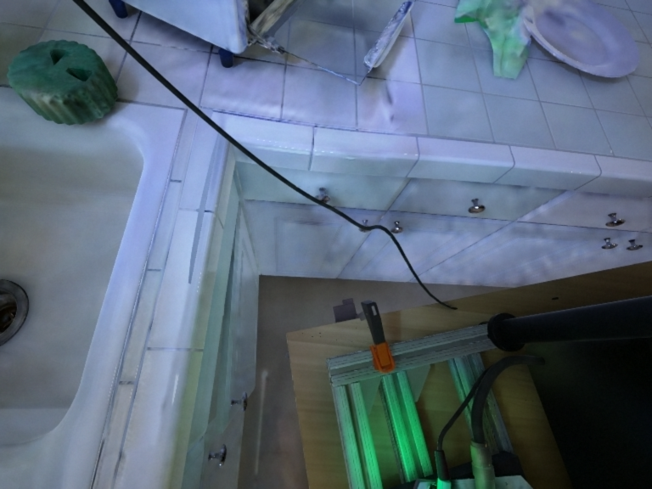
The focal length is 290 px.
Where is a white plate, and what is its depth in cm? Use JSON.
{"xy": [597, 46], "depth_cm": 59.7}
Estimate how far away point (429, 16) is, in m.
0.553
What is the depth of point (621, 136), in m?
0.513
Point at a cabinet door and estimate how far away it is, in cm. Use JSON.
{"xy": [485, 259], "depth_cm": 92.4}
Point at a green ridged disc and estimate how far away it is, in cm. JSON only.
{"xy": [44, 75], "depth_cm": 33.0}
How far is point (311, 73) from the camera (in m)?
0.455
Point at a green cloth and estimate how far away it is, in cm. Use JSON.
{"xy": [508, 31], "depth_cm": 54.7}
